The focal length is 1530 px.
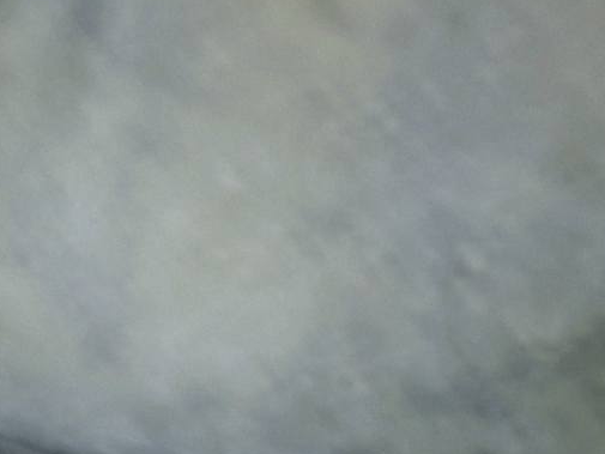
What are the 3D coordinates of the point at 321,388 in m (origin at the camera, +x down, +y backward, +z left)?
(0.047, -0.445, -0.006)

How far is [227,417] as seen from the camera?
462 mm

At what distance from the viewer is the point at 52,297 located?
465mm

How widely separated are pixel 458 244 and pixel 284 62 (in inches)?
2.63

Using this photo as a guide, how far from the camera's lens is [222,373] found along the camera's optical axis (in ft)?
1.492

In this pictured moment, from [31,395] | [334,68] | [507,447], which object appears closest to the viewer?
[334,68]

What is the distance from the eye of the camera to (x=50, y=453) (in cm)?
49.5

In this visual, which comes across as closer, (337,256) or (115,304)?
(337,256)

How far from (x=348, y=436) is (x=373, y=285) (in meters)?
0.053

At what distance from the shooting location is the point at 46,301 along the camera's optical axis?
466 millimetres

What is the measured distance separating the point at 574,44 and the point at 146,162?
127 mm

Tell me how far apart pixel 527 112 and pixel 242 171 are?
0.083 metres

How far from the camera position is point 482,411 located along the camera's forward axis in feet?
1.406

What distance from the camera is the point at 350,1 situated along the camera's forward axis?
38.7 cm

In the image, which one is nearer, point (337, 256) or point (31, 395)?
point (337, 256)

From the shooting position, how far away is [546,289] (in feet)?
1.326

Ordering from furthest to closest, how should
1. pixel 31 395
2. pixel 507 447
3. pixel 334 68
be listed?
1. pixel 31 395
2. pixel 507 447
3. pixel 334 68

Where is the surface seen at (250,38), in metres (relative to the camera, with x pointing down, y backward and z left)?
(-0.049, -0.402, 0.014)

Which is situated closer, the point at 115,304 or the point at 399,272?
the point at 399,272

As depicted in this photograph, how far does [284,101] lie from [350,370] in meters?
0.083

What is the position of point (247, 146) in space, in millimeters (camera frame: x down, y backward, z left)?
(-22, -417, 15)

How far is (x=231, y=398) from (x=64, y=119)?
98 mm

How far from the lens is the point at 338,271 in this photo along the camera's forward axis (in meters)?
0.424
